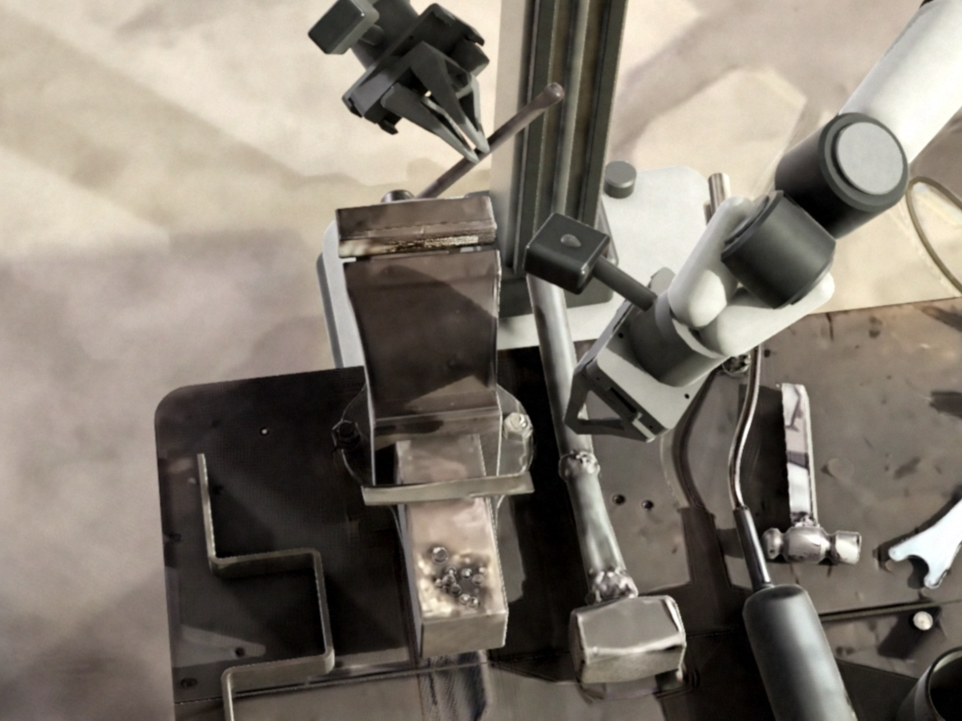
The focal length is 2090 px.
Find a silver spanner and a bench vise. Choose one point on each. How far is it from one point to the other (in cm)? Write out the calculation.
Silver spanner: pixel (925, 545), depth ≈ 151.8 cm
Bench vise: pixel (430, 323), depth ≈ 143.7 cm
Difference across the image ≈ 39.3 cm
Depth difference = 151.8 - 143.7 = 8.1 cm
Distance = √(difference across the image² + depth difference²) = √(39.3² + 8.1²) = 40.1 cm
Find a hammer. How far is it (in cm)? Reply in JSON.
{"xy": [635, 640], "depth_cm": 143.4}
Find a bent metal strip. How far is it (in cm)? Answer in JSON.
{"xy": [266, 560], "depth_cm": 148.1}
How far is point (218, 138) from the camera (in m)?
2.760
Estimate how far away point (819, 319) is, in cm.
162.4
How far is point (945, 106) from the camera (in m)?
1.285
